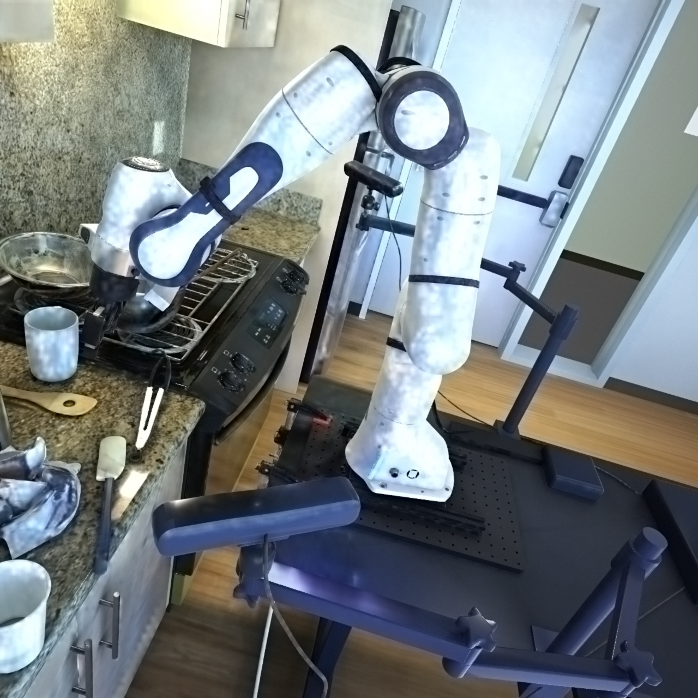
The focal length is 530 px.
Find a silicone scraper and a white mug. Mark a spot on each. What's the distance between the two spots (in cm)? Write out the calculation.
Silicone scraper: pixel (113, 465), depth ≈ 89.9 cm
White mug: pixel (51, 352), depth ≈ 99.9 cm
Gap in the image plane ≈ 24.8 cm
Depth gap = 99.9 − 89.9 = 10.0 cm
Straight-line distance = √(gap in the image plane² + depth gap²) = √(24.8² + 10.0²) = 26.7 cm
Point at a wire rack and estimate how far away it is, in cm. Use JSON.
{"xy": [216, 284], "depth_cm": 147.5}
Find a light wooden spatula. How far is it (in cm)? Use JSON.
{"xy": [81, 405], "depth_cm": 100.4}
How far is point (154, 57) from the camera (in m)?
1.697
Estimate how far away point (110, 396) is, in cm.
105.2
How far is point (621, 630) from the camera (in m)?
0.613
